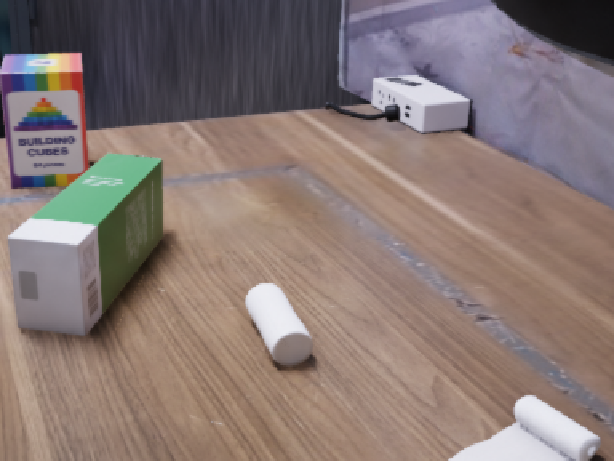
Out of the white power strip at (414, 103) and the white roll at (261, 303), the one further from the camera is the white power strip.
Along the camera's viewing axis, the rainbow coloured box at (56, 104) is 92.9 centimetres out.
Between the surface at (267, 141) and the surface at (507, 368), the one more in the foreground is the surface at (507, 368).
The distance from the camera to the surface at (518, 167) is 107.1 centimetres.
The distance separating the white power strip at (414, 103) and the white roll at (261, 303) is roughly 57.1 centimetres.
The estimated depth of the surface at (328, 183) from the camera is 100.1 centimetres.
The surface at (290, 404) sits 60.8 centimetres from the camera.
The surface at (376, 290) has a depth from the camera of 76.7 centimetres.
